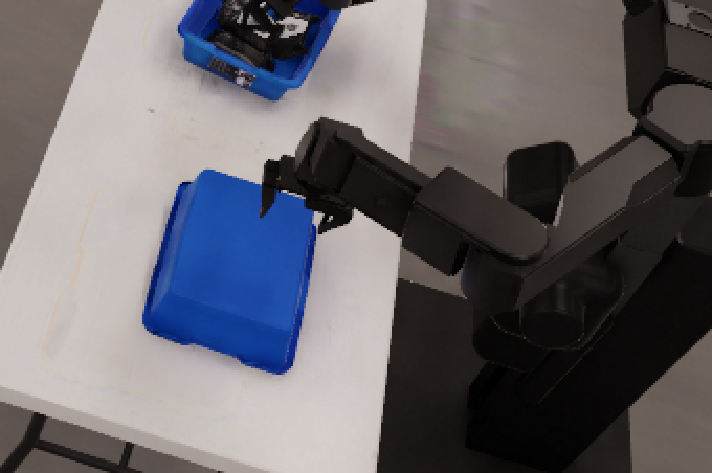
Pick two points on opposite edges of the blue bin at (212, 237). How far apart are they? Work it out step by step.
Physical span ≈ 24.1 cm
Opposite edges: (160, 247), (307, 291)
Span in pixels = √((307 - 160)² + (291 - 247)²) = 153 px
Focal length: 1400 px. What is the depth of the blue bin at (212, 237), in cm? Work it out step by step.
Depth = focal length × physical span / span in pixels = 1400 × 24.1 / 153 = 220.5 cm
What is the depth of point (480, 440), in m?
2.683
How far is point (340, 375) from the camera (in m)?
2.119
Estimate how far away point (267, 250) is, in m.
2.147
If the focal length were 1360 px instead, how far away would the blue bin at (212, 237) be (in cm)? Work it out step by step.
Depth = focal length × physical span / span in pixels = 1360 × 24.1 / 153 = 214.2 cm
